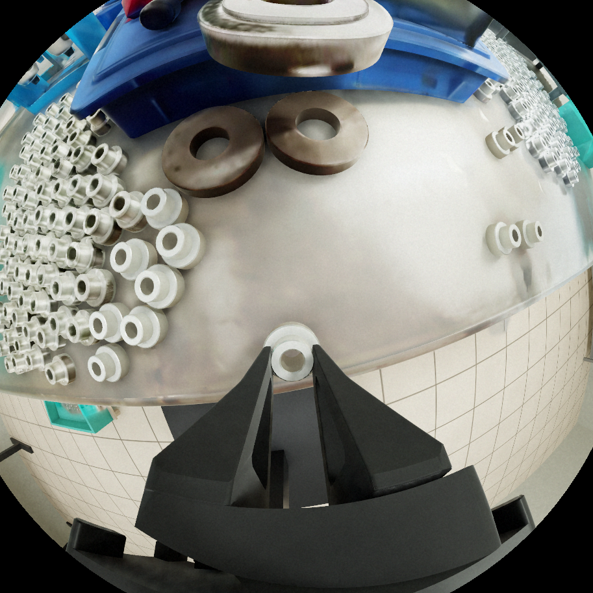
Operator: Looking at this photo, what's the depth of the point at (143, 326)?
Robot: 0.122 m
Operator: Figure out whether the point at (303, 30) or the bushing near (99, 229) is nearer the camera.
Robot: The point at (303, 30)
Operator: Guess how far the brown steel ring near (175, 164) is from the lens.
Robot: 0.129 m
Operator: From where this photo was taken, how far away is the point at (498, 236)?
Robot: 0.143 m
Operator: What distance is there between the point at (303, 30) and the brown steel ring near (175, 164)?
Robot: 0.122 m
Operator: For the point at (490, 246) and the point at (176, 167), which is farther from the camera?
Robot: The point at (490, 246)
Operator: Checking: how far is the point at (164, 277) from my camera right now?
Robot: 0.129 m
